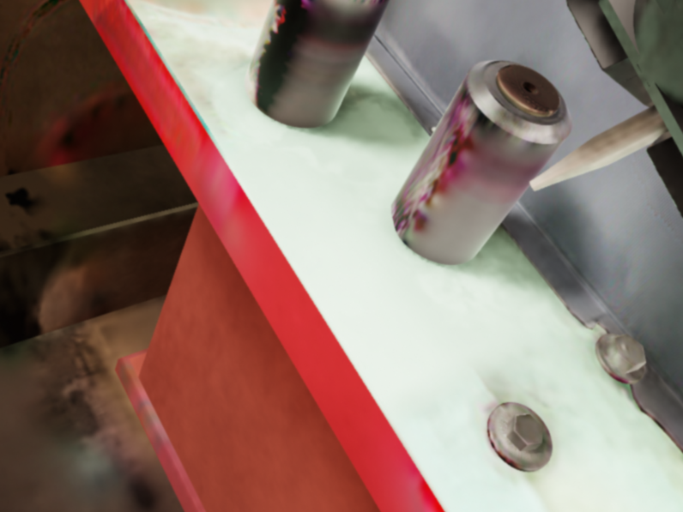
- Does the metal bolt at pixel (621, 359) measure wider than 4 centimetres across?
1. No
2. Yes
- 1
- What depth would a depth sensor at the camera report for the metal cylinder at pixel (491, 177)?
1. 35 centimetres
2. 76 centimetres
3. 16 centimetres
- 1
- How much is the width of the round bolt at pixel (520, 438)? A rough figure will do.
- 3 centimetres.
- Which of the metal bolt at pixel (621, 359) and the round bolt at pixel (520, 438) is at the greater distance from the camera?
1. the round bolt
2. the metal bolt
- 2
